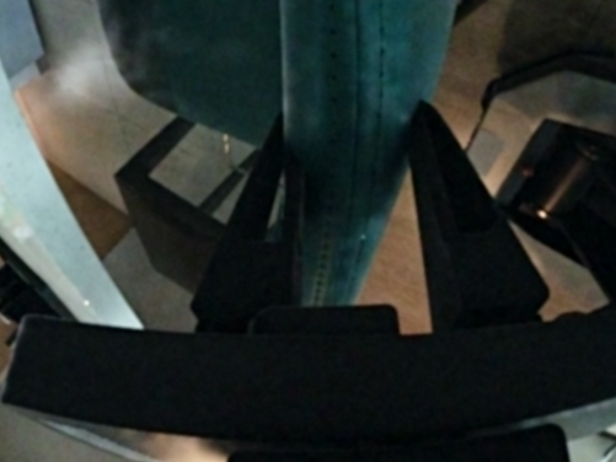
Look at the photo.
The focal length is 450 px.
Is point (460, 86) nearer to the camera than point (309, 317), or the other way round? -> Point (309, 317)
What distance is point (392, 71) from the camera at? -> ~84 millimeters
Which sits in front relative to the camera, point (151, 230) or point (263, 278)? -> Point (263, 278)
